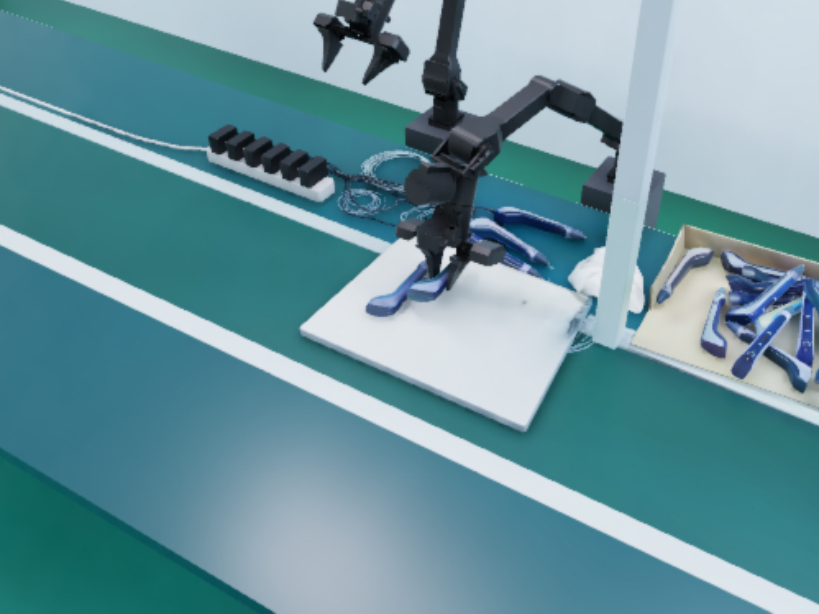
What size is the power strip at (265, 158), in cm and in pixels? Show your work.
Real size ≈ 29.5 cm
Opposite edges: (208, 137), (334, 185)
Size in pixels = √((334 − 208)² + (185 − 137)²) = 135 px
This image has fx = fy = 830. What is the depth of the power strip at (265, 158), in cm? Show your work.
Depth = focal length × real size / size in pixels = 830 × 29.5 / 135 = 181.4 cm
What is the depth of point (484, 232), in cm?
161.2
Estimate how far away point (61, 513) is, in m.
1.991
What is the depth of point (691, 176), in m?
3.080
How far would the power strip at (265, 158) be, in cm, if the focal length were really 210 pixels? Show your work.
Depth = focal length × real size / size in pixels = 210 × 29.5 / 135 = 45.9 cm
